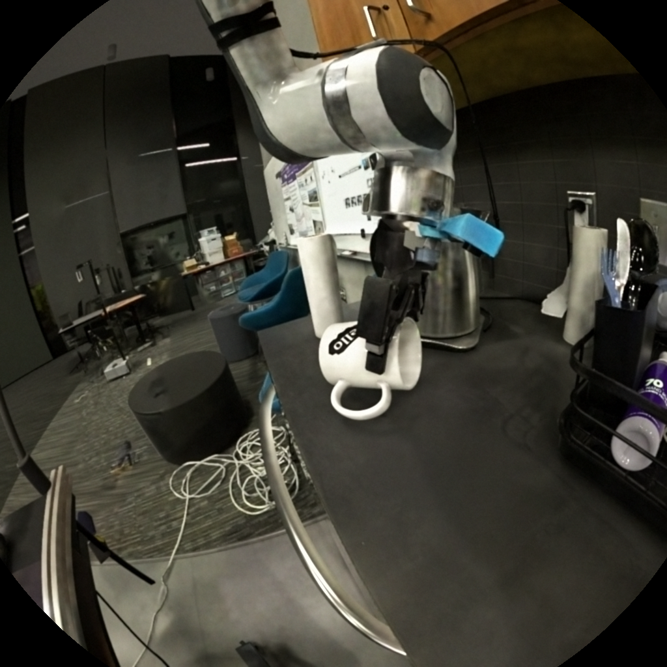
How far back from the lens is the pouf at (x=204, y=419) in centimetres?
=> 133.4
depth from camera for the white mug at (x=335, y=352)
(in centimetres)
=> 32.9
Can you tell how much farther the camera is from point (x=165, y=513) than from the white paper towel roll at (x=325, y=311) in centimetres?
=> 48.6
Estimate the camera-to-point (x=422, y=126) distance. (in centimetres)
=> 15.5
